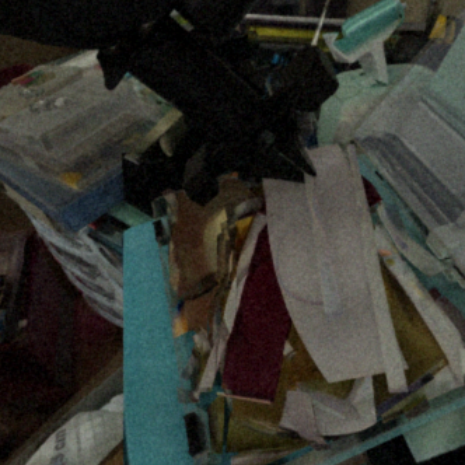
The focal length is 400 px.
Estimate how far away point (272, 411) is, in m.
0.31
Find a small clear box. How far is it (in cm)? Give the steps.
Position in the image: (53, 128)
Endpoints: (14, 146), (132, 84)
Apparent size = √((132 - 14)² + (146 - 84)²) = 133 px
True size ≈ 18.3 cm
Depth = focal length × true size / apparent size = 400 × 18.3 / 133 = 55.0 cm
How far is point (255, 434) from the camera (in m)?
0.30
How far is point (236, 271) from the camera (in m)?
0.40
